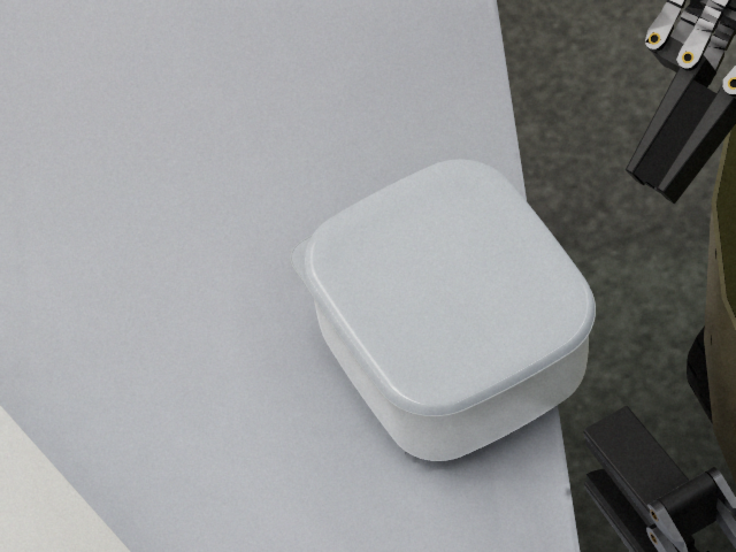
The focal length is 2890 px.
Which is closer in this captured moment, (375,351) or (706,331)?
(375,351)

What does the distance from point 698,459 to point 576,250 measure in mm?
204

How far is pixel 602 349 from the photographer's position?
2157 mm

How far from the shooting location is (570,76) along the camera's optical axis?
2.300 meters

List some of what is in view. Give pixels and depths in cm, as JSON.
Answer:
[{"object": "white snap-on lid", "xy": [437, 252], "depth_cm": 138.2}]

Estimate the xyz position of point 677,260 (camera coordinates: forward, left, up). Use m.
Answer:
(2.197, -0.236, 0.012)

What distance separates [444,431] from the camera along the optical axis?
135.6 centimetres

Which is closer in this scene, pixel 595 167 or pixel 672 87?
pixel 672 87

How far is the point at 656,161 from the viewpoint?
4.569ft

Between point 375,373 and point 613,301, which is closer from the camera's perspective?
point 375,373

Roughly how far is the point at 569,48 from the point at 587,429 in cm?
109.3

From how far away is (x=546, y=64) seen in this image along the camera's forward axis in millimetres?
2308

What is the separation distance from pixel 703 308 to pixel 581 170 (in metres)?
0.157

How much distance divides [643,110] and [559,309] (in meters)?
0.937

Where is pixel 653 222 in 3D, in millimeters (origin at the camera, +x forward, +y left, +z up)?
(2217, -220, 41)

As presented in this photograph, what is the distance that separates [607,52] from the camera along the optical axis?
2.311 m

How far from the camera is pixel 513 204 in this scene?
1393 mm

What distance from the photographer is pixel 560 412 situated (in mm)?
2130
